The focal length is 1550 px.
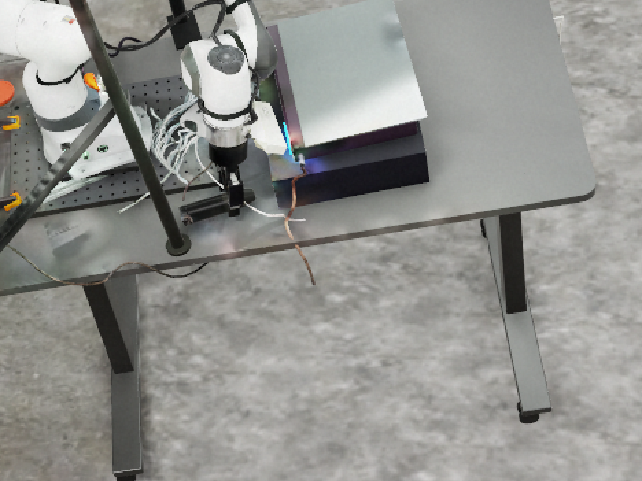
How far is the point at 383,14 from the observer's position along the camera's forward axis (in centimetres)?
312.3

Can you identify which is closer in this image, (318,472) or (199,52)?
(199,52)

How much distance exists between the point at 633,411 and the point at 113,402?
1.236 m

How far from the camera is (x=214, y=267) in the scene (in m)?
4.054

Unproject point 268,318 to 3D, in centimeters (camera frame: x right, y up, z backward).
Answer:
(-13.4, -19.8, -393.7)

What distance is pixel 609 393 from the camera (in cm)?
368.8

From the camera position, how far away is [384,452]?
3.666 m

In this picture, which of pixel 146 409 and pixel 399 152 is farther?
pixel 146 409

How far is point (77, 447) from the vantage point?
377.6 centimetres

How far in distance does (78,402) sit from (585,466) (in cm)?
124.5

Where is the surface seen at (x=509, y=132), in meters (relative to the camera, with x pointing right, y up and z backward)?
(0.373, 0.214, -3.079)

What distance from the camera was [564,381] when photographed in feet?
12.215

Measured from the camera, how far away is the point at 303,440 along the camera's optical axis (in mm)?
3712

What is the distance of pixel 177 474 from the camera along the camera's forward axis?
12.130 ft

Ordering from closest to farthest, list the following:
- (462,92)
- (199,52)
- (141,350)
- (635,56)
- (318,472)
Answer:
(199,52) → (462,92) → (318,472) → (141,350) → (635,56)

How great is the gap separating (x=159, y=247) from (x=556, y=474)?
114.3cm

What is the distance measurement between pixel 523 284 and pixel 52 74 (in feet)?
4.279
